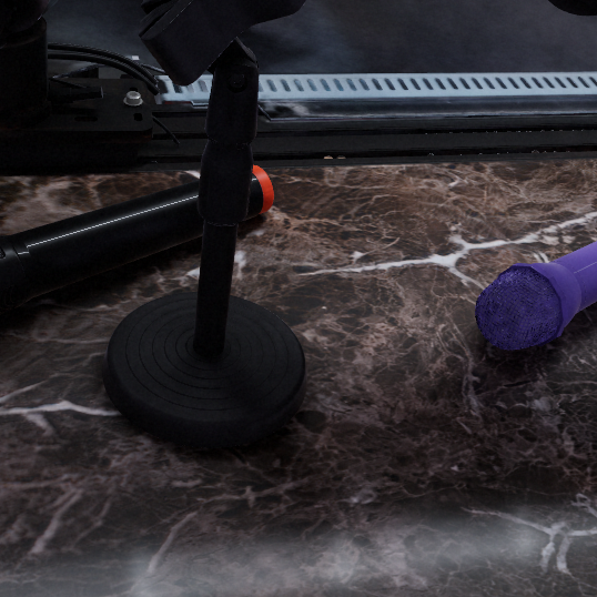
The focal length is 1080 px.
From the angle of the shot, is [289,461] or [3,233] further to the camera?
[3,233]

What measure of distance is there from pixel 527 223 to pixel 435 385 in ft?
0.62

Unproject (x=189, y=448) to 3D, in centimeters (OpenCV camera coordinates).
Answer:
(-5.6, 7.7, 55.3)

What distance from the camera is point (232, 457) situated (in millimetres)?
552

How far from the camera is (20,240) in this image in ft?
1.96

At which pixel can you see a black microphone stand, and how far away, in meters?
(173, 364), 0.570 meters

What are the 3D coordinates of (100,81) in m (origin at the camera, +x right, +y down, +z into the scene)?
(-0.141, -0.155, 0.767)

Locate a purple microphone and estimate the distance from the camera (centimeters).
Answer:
(563, 286), 62.7 centimeters

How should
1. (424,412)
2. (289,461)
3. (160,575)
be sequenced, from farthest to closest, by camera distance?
1. (424,412)
2. (289,461)
3. (160,575)

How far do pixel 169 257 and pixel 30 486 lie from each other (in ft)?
0.64

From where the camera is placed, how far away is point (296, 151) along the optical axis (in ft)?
2.58

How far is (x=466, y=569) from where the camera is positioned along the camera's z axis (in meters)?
0.52

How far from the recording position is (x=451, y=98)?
34.28 inches

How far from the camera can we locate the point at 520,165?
2.659 ft

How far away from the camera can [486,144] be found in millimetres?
827

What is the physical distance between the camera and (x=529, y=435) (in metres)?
0.59

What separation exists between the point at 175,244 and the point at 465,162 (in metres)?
0.25

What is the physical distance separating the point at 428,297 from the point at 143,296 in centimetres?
17.7
